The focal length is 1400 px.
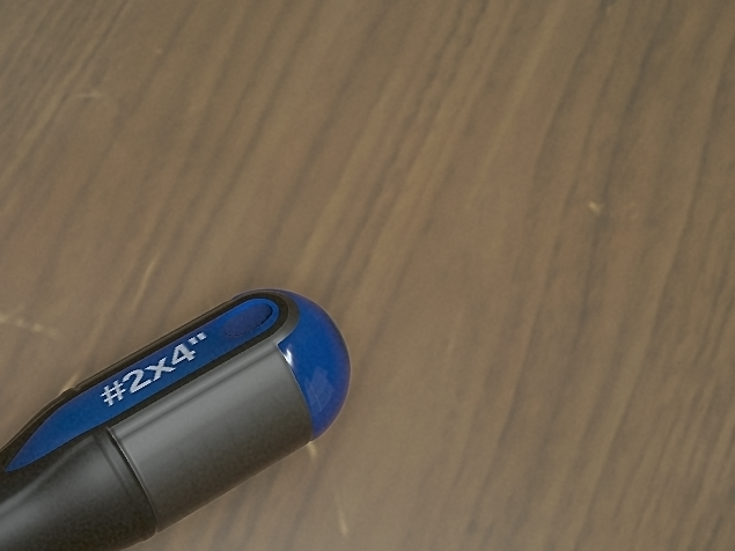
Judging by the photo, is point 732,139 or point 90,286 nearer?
point 90,286

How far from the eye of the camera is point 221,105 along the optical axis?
33.3 centimetres

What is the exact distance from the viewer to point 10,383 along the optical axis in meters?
0.29

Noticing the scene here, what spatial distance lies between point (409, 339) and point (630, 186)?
72 mm

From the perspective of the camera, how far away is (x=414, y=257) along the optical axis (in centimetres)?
32.6

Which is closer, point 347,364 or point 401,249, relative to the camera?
point 347,364

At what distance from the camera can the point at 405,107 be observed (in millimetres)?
343

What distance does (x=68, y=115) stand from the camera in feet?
1.06

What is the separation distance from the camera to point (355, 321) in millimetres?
317

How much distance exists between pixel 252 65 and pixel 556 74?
0.253ft

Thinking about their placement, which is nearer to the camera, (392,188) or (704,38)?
(392,188)

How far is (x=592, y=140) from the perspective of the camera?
1.146 ft

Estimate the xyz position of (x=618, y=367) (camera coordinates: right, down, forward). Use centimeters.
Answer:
(5.8, 2.1, 32.5)

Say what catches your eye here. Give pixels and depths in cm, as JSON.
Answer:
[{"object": "screwdriver", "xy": [283, 361], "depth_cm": 27.2}]

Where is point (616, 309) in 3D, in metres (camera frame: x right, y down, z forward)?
(0.058, 0.008, 0.331)

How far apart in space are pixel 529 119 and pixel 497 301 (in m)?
0.05

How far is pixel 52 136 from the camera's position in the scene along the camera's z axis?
321mm

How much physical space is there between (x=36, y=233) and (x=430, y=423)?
9.7cm
